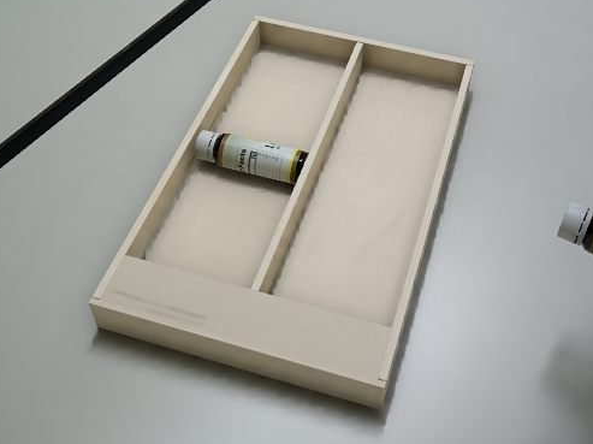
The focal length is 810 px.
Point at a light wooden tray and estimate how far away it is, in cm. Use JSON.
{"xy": [384, 123], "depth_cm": 60.3}
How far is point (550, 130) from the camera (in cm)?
60.7
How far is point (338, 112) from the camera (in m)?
0.59
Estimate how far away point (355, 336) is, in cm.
45.8
